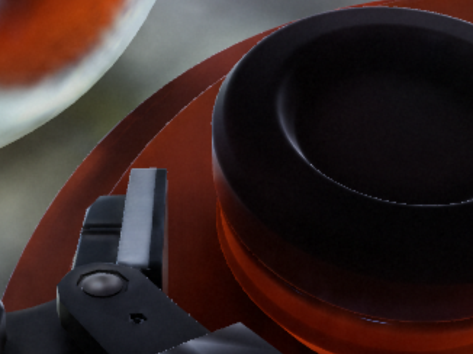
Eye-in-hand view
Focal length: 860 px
Looking through the camera, point (179,179) is about 18.6cm away.
To reach point (179,179), the hand has to go left.
